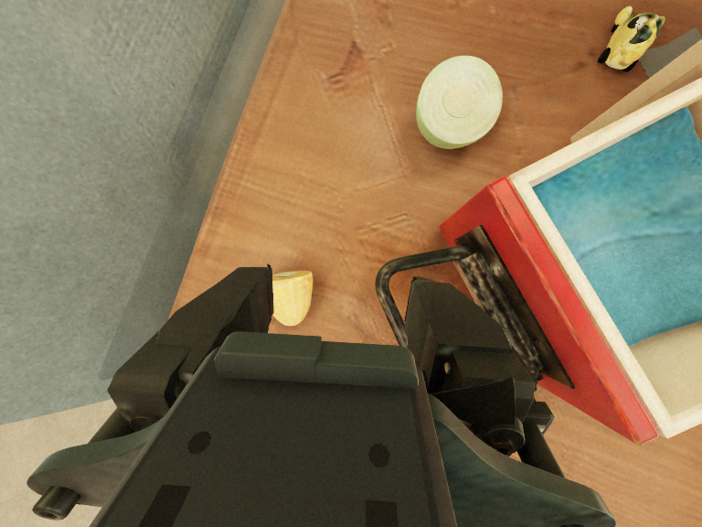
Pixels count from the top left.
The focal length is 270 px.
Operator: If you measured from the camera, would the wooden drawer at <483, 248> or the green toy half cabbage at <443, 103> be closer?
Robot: the wooden drawer
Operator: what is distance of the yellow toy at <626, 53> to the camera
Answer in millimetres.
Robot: 178mm
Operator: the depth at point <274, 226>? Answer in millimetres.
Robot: 206mm
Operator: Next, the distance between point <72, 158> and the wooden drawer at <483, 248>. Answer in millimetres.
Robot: 278mm
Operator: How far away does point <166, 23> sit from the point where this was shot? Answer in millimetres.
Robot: 220mm
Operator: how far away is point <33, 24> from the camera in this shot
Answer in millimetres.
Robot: 165mm
